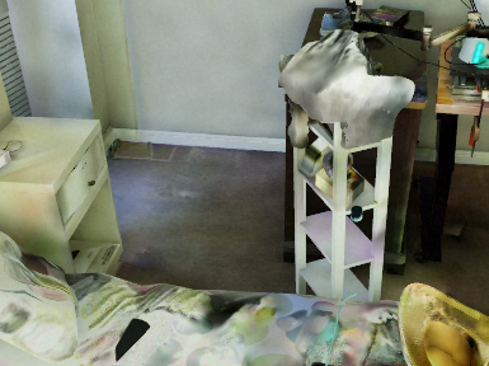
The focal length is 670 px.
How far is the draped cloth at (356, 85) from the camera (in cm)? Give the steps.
Actual size ≈ 33.5 cm
Edges: (288, 100), (402, 76)
Size in pixels = √((402 − 288)² + (100 − 76)²) = 116 px
Depth = focal length × actual size ÷ size in pixels = 670 × 33.5 ÷ 116 = 193.5 cm
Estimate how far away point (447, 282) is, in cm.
265.4
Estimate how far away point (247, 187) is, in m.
3.29
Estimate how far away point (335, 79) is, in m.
1.76
